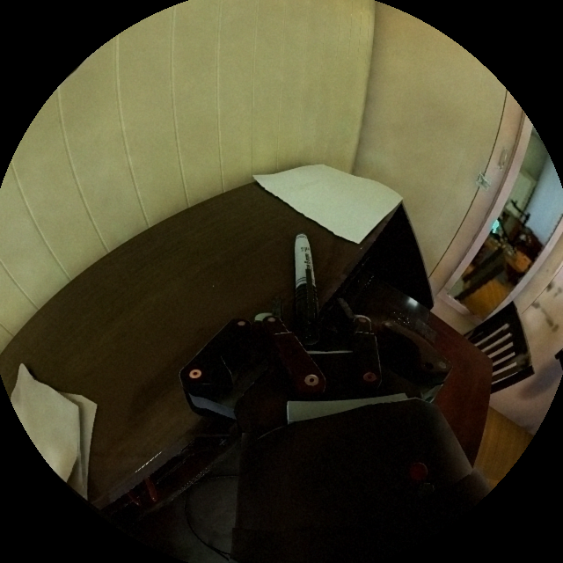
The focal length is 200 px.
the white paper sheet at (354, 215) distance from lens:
30.3 centimetres
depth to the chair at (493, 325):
53.5 centimetres
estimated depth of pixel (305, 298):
16.7 centimetres
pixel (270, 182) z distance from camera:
37.9 centimetres
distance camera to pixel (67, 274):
18.8 centimetres
